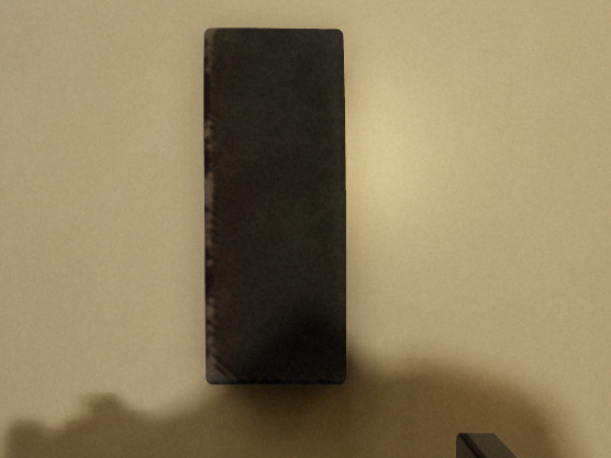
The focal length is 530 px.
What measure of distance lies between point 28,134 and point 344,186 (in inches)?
5.16

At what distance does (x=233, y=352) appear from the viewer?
180 millimetres

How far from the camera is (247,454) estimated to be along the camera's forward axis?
20.7cm

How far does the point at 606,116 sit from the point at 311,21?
122 mm

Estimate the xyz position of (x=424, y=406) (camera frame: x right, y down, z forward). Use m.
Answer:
(0.047, 0.070, 0.208)

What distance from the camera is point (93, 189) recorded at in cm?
21.0

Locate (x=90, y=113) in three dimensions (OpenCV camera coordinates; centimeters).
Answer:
(-8.7, -4.7, 21.1)

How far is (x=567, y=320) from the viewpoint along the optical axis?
0.209 meters

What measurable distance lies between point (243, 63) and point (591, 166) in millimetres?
141

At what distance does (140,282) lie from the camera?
209mm

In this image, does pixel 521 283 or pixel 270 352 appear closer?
pixel 270 352

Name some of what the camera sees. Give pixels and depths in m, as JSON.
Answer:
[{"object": "black eraser block", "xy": [296, 130], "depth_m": 0.182}]

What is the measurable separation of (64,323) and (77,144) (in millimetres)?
72

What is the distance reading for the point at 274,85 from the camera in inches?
7.19

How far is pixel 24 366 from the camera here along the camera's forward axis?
0.208 meters

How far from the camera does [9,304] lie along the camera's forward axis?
20.9cm
